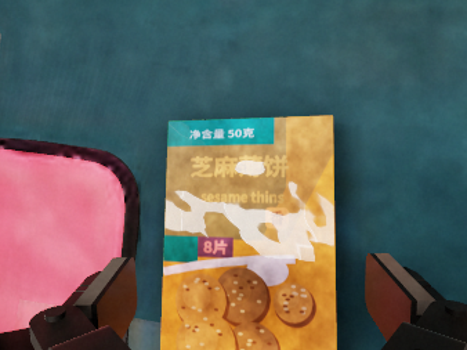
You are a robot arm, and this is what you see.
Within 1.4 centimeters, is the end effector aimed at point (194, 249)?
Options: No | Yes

No

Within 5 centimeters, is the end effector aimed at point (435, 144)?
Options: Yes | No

No

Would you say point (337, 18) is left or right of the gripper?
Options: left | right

right

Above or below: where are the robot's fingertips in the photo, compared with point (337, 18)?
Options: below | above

below

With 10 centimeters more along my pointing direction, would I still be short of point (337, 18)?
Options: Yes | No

No

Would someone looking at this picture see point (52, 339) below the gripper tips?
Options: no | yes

yes

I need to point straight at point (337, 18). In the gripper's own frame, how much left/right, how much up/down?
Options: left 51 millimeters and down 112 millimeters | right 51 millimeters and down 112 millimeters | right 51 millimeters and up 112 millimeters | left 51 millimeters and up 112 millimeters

right 51 millimeters and up 112 millimeters

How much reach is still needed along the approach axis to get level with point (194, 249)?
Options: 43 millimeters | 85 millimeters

43 millimeters

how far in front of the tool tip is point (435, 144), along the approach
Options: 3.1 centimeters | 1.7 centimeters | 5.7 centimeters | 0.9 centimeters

5.7 centimeters

